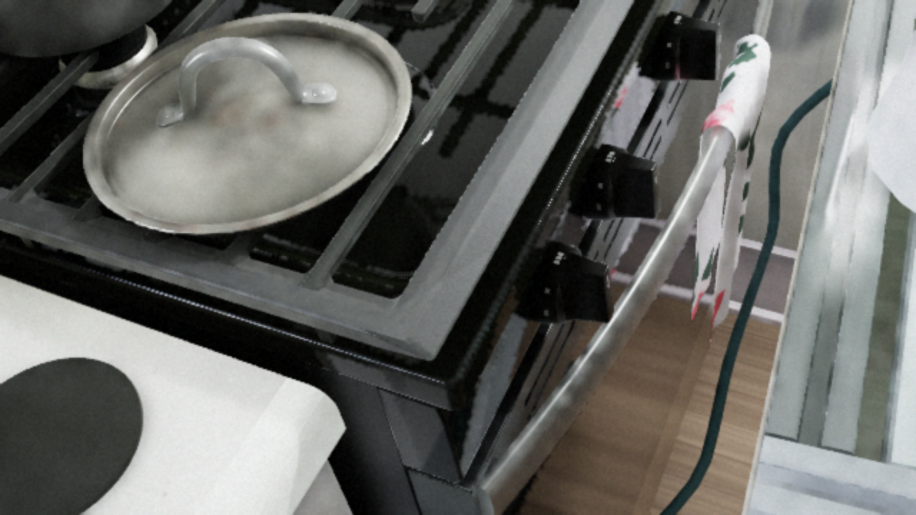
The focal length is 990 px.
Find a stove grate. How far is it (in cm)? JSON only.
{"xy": [186, 263], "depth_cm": 52.2}
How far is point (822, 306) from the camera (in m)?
0.493
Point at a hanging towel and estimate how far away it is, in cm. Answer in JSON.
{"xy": [753, 70], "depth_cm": 79.8}
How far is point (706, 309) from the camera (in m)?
1.362
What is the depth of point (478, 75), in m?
0.699
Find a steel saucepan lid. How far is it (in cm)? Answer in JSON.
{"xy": [254, 139], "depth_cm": 55.5}
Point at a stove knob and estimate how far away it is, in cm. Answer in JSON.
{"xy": [580, 289], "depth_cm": 59.7}
